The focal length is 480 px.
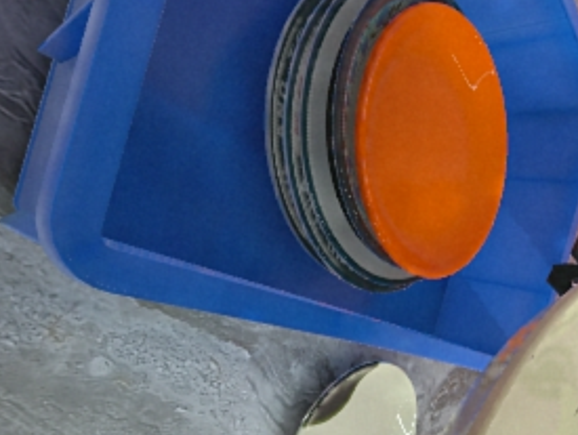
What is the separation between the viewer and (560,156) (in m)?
0.390

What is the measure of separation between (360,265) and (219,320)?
87 millimetres

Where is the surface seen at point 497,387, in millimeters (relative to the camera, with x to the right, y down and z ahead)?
(35, 28, 70)

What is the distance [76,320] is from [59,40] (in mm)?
112

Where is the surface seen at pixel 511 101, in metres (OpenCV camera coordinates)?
(0.197, -0.095, 0.418)

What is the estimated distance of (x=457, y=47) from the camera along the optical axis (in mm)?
303

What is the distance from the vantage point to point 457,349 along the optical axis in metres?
0.259

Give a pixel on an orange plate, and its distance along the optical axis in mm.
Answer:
(450,200), 315 mm

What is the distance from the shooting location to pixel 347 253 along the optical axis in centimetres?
27.2

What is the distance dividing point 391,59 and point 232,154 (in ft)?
0.322

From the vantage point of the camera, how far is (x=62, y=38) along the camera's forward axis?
0.189m

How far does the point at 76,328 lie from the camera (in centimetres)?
22.8

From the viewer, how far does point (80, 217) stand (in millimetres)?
132

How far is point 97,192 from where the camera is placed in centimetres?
13.5

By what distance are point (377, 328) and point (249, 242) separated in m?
0.098
